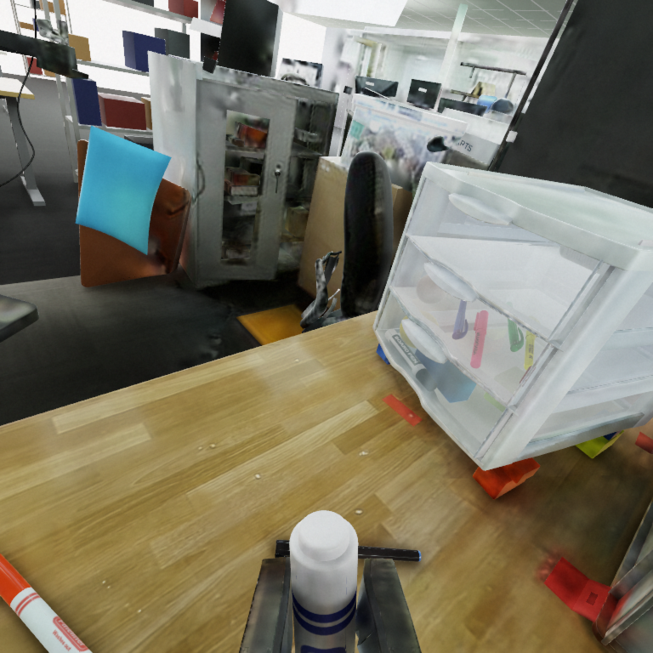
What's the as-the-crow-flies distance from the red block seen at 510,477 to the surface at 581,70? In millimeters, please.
1235
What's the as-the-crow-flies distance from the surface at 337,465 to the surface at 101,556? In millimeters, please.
235
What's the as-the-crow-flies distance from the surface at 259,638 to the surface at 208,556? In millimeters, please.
306
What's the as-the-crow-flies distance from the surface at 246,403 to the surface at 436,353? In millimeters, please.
247
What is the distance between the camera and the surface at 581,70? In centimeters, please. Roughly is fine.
106
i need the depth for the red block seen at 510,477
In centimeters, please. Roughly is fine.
41
